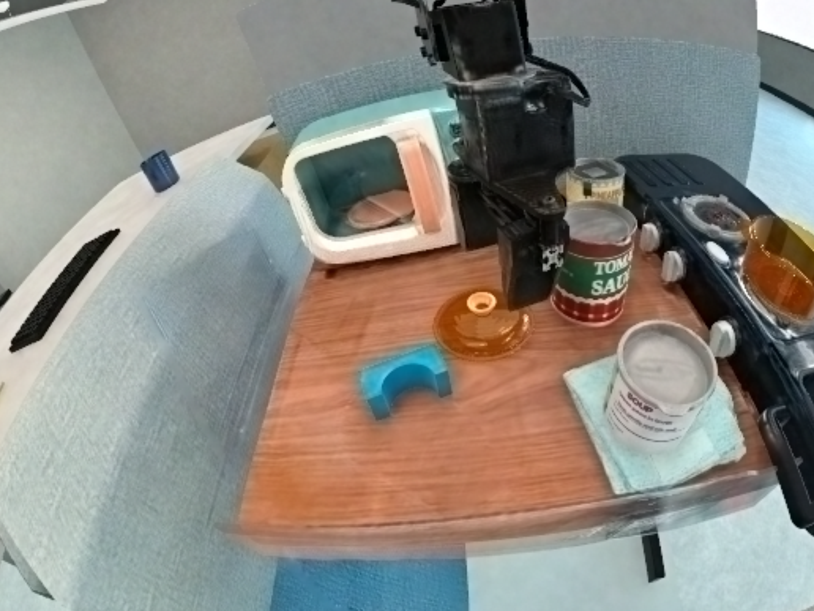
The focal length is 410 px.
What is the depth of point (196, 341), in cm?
39.9
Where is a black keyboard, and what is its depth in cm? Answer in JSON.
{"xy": [30, 327], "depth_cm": 58.9}
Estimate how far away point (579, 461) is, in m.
0.23
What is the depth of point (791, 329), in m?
0.18
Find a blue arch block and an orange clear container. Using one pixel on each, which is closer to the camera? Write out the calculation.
Blue arch block: pixel (412, 363), depth ≈ 29.3 cm
Orange clear container: pixel (778, 278), depth ≈ 17.6 cm
Depths: 17.6 < 29.3
Closer to the camera: orange clear container
